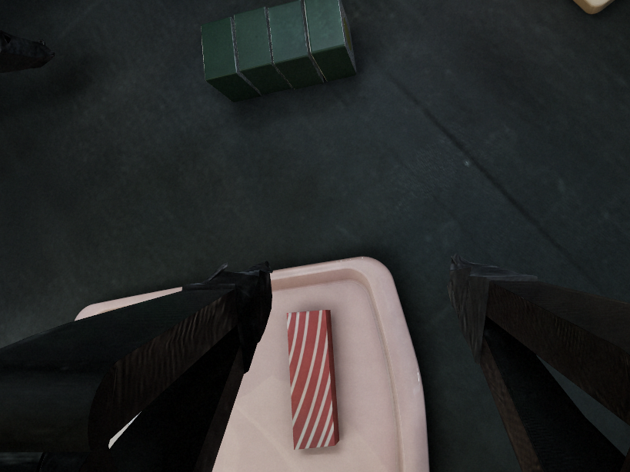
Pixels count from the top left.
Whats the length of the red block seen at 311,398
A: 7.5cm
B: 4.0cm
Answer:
A: 7.5cm
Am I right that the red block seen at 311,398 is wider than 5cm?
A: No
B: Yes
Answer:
A: No
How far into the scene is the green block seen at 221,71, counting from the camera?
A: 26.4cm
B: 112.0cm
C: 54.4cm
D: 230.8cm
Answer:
A: 26.4cm
